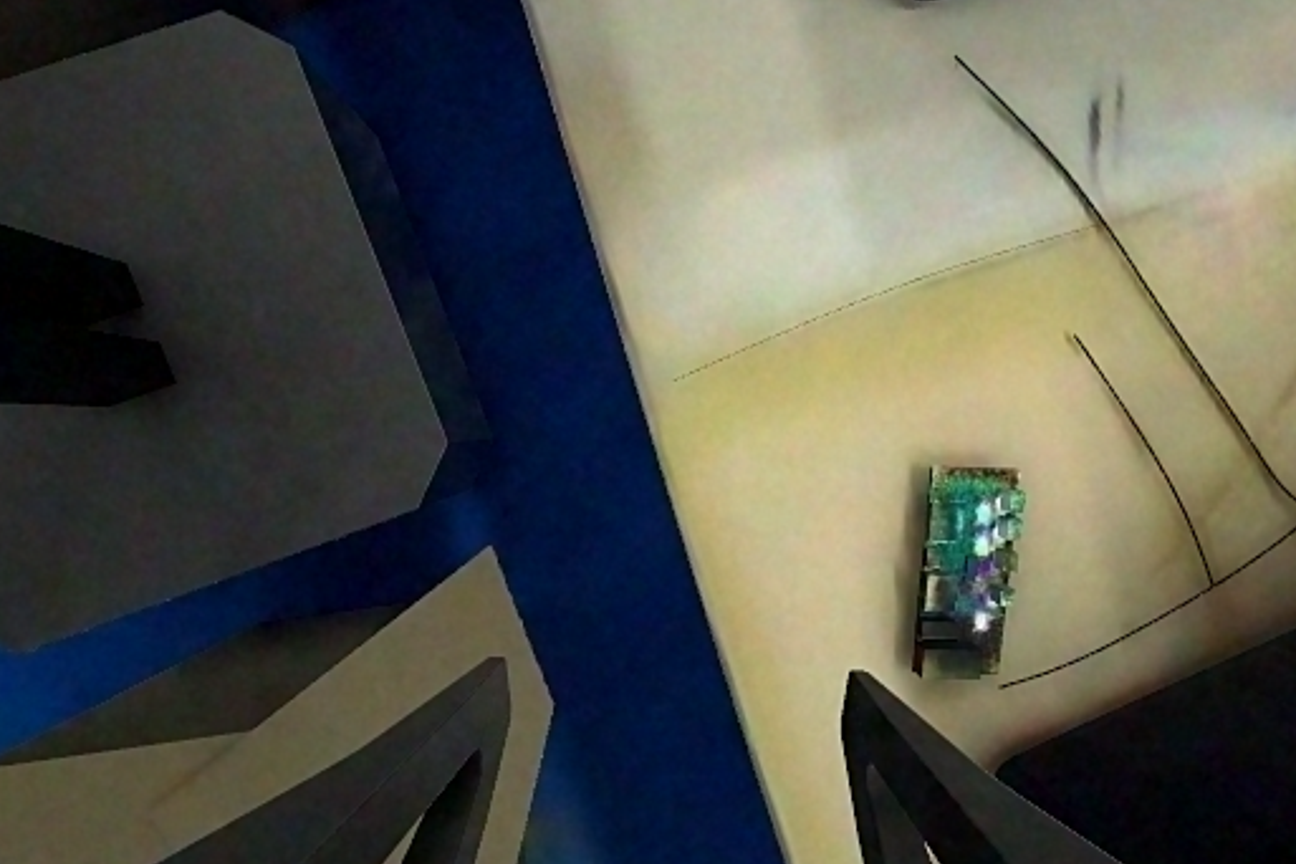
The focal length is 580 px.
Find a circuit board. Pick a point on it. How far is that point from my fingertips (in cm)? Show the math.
Where the fingertips would meet: at (675, 698), depth ≈ 10.4 cm
Circuit board: at (958, 524), depth ≈ 20.8 cm
Forward = object depth - fingertip depth = 20.8 - 10.4 = 10.4 cm
Right of the fingertips ≈ 10.2 cm
Down from the fingertips ≈ -1.7 cm
Total distance = √(forward² + right² + down²) = √(10.4² + 10.2² + (-1.7)²) = 14.7 cm
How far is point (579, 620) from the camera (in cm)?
95.1
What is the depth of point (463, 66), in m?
0.905
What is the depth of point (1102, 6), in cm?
21.5
